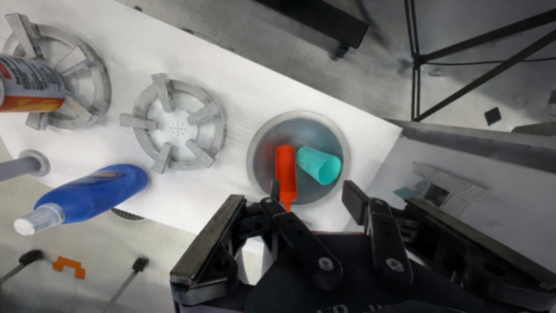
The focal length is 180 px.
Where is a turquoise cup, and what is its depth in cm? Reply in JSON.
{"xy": [329, 163], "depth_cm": 30.6}
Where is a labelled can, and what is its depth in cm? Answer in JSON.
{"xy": [24, 92], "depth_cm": 19.4}
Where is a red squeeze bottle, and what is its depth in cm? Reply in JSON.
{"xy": [287, 182], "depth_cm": 28.3}
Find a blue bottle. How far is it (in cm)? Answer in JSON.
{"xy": [85, 205], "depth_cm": 20.1}
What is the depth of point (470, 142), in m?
0.197
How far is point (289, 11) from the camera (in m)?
0.535
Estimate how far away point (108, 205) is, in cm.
22.4
